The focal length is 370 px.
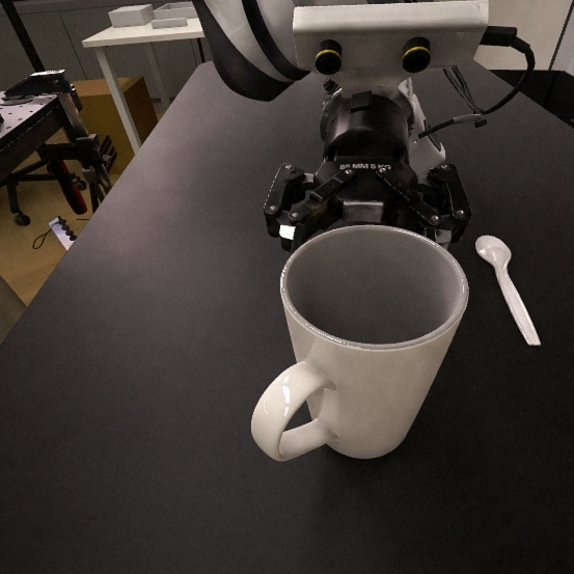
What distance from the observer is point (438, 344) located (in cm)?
14.6

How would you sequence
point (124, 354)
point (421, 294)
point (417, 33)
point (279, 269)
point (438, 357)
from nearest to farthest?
1. point (438, 357)
2. point (421, 294)
3. point (417, 33)
4. point (124, 354)
5. point (279, 269)

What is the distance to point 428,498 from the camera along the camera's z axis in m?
0.213

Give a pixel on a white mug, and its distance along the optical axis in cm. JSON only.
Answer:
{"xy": [358, 319], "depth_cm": 24.3}

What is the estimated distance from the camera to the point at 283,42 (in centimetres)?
34.1

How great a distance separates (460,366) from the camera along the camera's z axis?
27.4 cm

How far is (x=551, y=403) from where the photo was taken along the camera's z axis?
24.7cm

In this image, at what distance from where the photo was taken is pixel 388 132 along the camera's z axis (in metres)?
0.286

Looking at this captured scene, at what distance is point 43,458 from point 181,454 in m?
0.096

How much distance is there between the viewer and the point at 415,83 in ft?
2.531

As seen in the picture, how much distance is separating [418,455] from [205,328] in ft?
0.644

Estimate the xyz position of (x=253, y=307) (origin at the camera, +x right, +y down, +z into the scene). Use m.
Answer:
(-0.030, 0.019, 0.340)

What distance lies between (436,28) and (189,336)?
296mm

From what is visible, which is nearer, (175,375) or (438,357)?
(438,357)

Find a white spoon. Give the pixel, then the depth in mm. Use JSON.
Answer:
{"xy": [500, 251], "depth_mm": 345}

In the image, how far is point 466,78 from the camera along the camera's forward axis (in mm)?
769

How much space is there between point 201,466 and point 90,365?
13.7 cm

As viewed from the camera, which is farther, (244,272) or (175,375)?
(244,272)

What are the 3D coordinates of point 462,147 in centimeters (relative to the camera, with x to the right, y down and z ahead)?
(25.9, -20.4, 53.7)
